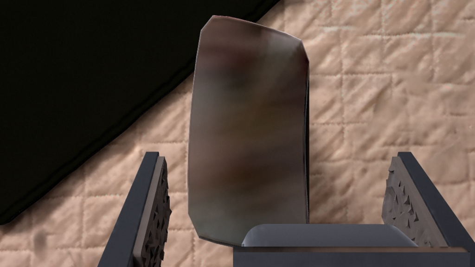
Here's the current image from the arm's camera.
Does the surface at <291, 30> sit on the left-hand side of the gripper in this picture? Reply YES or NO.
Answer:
NO.
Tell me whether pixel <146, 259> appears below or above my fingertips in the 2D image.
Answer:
Below.
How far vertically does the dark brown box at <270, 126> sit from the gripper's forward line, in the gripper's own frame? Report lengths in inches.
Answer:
Up by 0.2 inches.
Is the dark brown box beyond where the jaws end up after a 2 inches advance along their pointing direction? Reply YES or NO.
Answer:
NO.
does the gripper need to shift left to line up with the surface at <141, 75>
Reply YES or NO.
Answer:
YES.
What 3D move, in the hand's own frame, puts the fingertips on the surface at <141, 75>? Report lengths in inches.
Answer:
Left by 2.8 inches; down by 0.9 inches; forward by 5.8 inches.
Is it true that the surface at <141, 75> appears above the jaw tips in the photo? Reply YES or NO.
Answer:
YES.
